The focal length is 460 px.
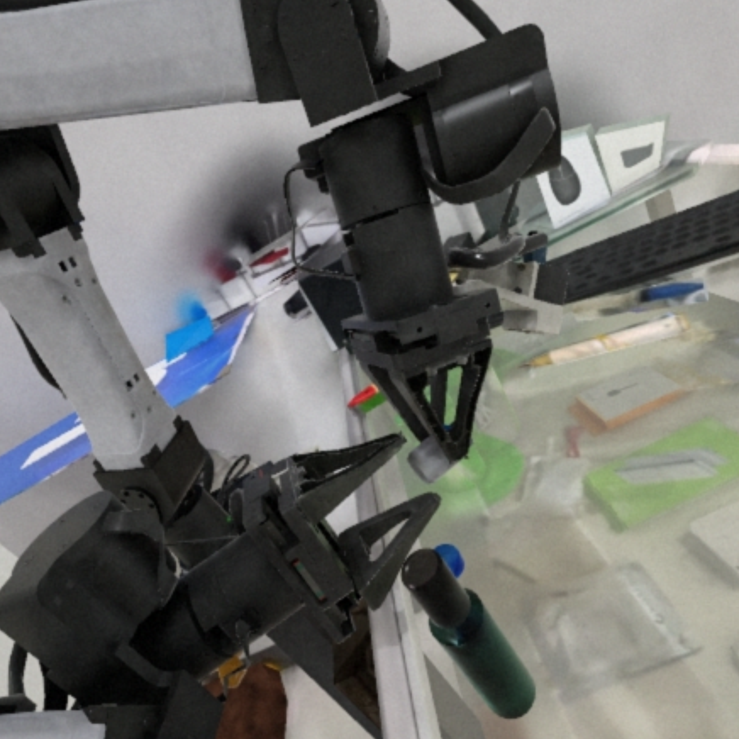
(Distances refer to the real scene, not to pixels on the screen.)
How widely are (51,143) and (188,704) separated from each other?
0.366 meters

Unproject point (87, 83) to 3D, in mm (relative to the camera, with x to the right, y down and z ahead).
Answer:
(-152, -154, 242)

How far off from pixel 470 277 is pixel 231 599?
243 millimetres

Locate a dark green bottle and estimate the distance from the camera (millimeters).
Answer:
(478,660), 219 millimeters

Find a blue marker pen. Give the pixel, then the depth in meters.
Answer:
[668, 297], 0.435 meters

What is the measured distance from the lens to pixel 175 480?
0.411 m

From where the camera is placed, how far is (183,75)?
0.233 metres

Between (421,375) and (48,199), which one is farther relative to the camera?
(48,199)

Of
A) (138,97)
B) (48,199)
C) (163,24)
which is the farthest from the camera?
(48,199)

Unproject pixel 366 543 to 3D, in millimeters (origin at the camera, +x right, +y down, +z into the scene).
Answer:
(-2, 121, 326)

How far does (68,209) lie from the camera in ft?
1.078

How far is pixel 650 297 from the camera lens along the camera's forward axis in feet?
1.459

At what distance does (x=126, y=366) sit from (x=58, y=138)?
0.569ft

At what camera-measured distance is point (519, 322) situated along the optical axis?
1.020 feet

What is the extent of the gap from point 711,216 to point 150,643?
0.641 m

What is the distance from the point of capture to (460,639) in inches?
8.42

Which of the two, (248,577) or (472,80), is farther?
(248,577)

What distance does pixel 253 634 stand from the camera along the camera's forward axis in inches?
10.59

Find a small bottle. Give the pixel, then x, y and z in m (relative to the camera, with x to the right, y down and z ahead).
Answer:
[426, 470], at (0.036, 0.064, 0.295)

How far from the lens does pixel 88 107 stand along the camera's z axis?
0.250 meters
